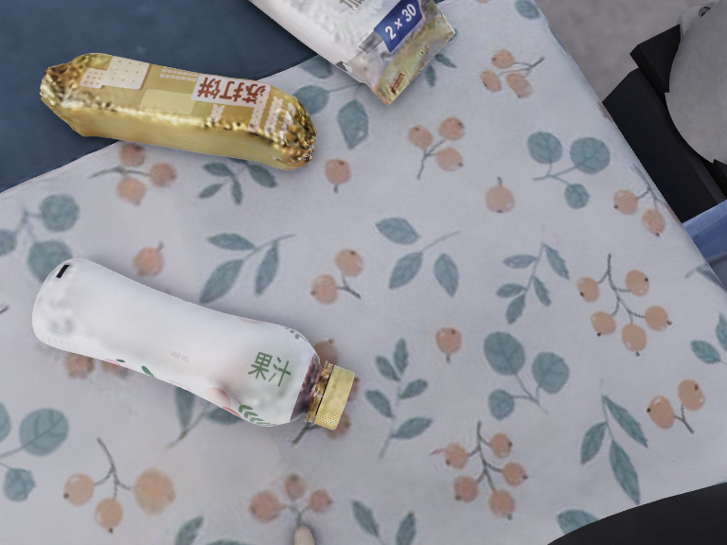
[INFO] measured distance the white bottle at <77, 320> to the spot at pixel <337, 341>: 18.8 centimetres
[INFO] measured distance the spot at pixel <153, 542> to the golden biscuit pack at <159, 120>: 30.5 centimetres
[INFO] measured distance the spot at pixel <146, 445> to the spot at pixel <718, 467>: 44.1 centimetres
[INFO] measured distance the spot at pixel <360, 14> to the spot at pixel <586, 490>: 41.0 centimetres
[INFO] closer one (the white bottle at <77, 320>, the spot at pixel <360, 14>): The white bottle at <77, 320>
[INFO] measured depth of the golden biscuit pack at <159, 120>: 48.9 centimetres
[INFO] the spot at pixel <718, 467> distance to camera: 52.3 centimetres
